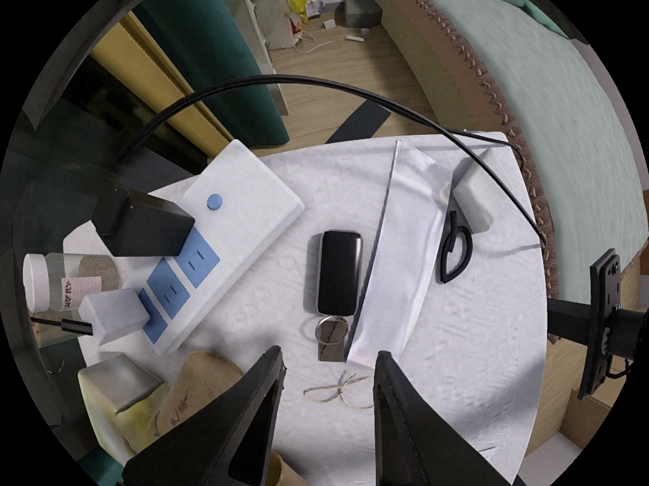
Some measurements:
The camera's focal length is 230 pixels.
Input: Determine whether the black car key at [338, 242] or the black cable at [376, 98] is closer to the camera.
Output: black cable
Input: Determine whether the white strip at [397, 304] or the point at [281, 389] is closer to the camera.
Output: point at [281, 389]
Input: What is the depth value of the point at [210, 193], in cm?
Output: 14.7
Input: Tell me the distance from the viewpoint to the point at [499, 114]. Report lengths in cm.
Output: 49.2
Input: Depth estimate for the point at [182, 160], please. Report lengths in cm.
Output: 71.8
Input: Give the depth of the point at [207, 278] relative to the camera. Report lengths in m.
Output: 0.143
